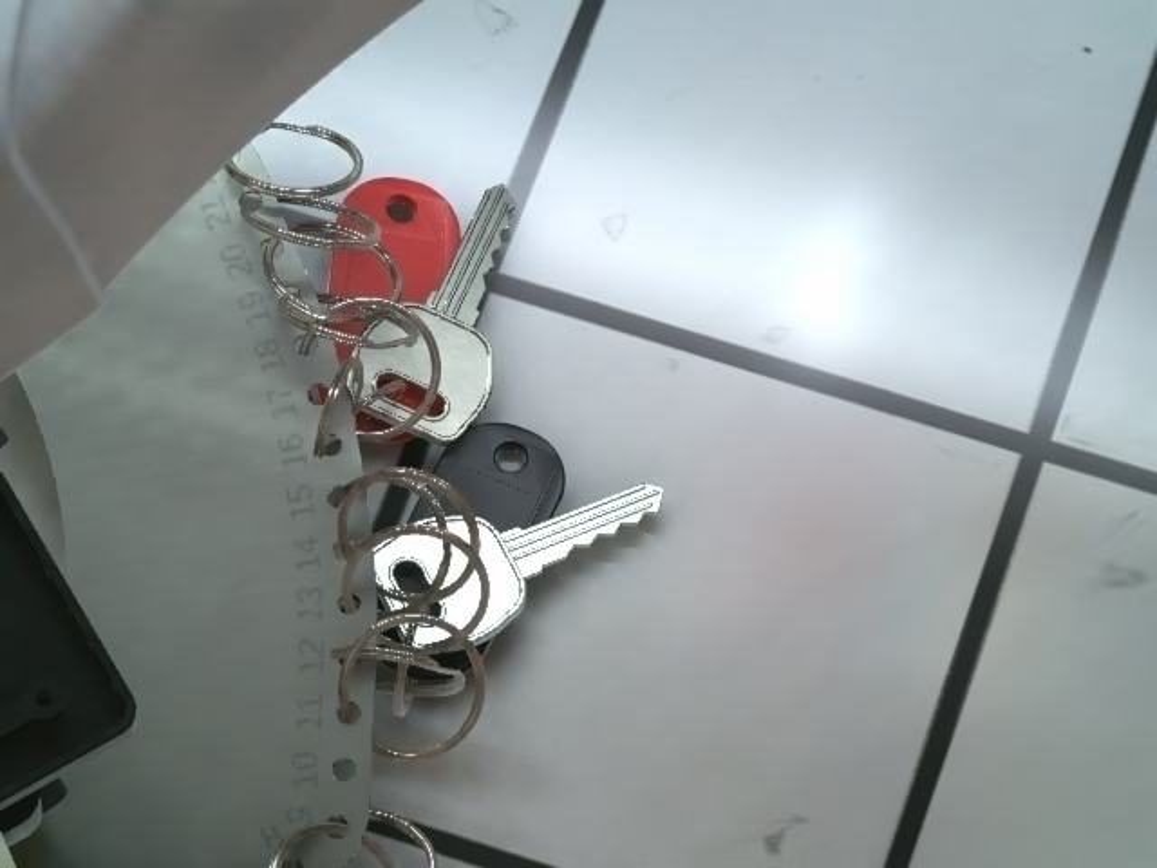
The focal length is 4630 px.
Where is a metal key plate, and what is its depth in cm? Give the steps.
Location: (165, 384)
Opposite edges: (58, 493), (464, 499)
Size in pixels = √((464 − 58)² + (499 − 493)²) = 406 px
Physical size ≈ 6.8 cm
Distance = focal length × physical size ÷ size in pixels = 4630 × 6.8 ÷ 406 = 77.5 cm
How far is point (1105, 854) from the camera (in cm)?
75.6
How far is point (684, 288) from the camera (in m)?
0.80
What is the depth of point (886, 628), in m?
0.77
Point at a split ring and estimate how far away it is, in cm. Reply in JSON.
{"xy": [326, 420], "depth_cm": 75.3}
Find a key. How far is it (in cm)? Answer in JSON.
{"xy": [465, 396], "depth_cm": 78.6}
